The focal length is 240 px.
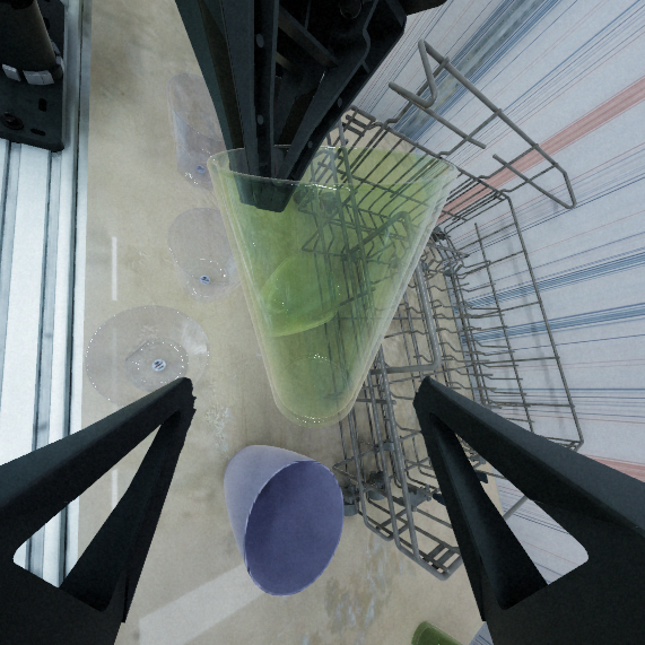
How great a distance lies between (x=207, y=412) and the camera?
0.862ft

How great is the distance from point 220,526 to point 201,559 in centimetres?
3.0

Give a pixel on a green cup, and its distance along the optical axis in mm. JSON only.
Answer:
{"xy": [328, 236], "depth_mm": 61}

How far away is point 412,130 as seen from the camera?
0.762 metres

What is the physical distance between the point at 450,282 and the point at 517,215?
0.191 m

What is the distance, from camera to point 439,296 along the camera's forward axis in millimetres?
613

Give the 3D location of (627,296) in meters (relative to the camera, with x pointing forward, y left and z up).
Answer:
(0.444, -0.509, 0.039)

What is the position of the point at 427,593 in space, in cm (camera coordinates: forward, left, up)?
(37.4, -16.2, -43.8)

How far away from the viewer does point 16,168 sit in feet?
0.745

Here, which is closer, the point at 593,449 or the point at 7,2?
the point at 7,2

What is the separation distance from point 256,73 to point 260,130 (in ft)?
0.047

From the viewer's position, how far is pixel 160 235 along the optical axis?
283mm

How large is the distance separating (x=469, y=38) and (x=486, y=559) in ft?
3.034

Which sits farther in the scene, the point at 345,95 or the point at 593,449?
the point at 593,449

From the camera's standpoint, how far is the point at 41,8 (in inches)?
10.25

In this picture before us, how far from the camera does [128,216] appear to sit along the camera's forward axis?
26.8cm

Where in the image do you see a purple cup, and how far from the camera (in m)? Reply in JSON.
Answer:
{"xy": [278, 512], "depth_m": 0.242}

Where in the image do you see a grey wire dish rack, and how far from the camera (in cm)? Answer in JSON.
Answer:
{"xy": [411, 494], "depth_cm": 30.3}

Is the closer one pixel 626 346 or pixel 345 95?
pixel 345 95

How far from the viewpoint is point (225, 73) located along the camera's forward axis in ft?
0.278
